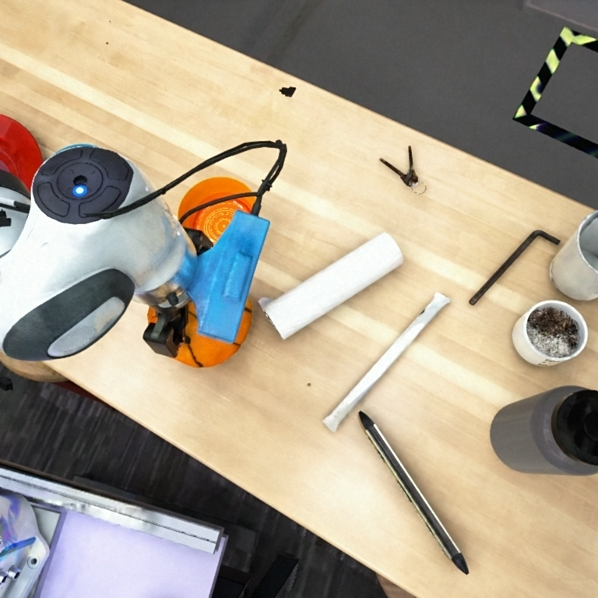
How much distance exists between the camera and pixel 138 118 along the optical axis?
2.971 ft

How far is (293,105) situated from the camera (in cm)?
89.4

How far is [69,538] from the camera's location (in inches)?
31.39

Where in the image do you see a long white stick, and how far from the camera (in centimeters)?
(421, 321), 76.3 centimeters

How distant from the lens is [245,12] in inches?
85.26

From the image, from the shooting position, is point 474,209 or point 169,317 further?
point 474,209

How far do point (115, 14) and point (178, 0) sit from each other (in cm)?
141.6

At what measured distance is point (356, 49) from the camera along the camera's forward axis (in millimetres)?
2092

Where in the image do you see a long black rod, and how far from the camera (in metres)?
(430, 518), 0.663 metres

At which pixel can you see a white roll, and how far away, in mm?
(298,298), 741 mm

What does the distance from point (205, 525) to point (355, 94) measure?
5.602ft

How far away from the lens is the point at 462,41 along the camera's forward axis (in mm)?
2082

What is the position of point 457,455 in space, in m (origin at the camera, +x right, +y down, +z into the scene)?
(0.209, 0.207, 0.721)

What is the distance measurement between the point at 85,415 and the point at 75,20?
1181 millimetres

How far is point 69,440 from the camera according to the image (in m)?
1.708

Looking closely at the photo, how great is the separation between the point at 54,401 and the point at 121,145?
1142 mm

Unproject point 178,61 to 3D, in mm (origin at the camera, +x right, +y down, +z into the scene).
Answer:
(-206, -406, 934)

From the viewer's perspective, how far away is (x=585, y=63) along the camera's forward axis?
203.1 cm

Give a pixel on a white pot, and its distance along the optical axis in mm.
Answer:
(561, 339), 718 mm

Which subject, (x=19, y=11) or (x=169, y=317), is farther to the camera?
(x=19, y=11)

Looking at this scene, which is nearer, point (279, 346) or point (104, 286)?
point (104, 286)
